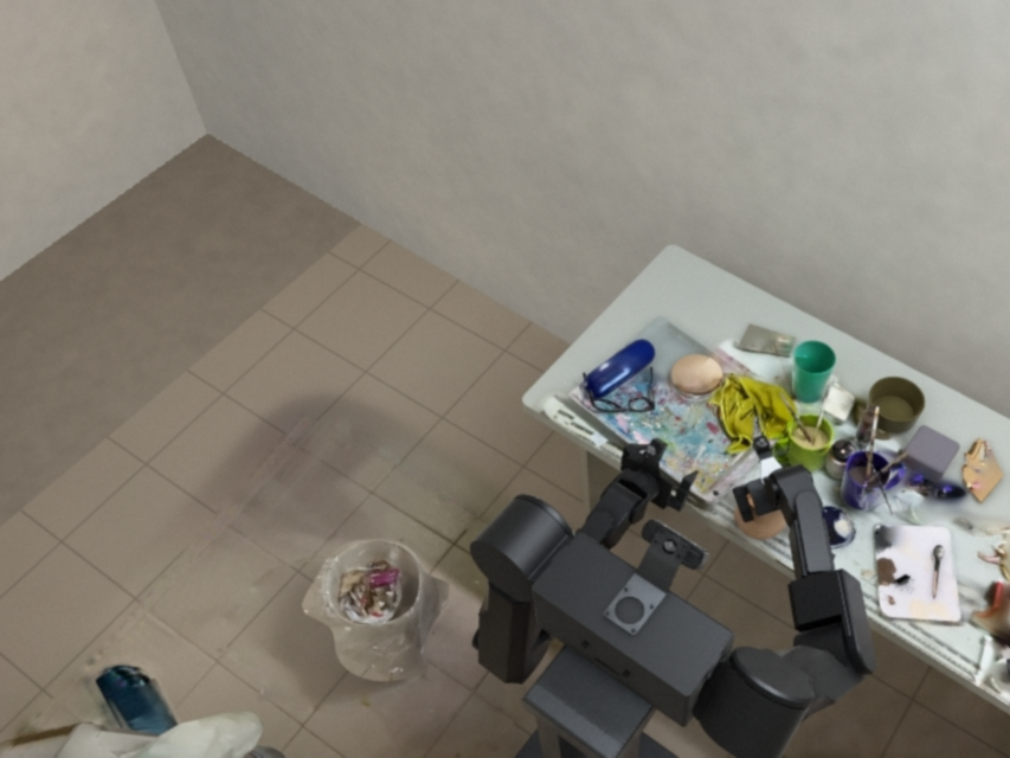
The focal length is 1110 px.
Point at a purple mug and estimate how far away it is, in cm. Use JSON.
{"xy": [857, 462], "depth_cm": 217.4}
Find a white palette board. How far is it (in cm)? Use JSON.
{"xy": [913, 546], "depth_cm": 212.4}
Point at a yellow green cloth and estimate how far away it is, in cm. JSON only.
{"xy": [774, 412], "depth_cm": 226.9}
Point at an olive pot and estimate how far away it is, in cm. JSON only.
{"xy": [888, 398], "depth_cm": 233.0}
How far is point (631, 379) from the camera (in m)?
2.37
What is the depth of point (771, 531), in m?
2.13
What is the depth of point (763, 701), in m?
1.41
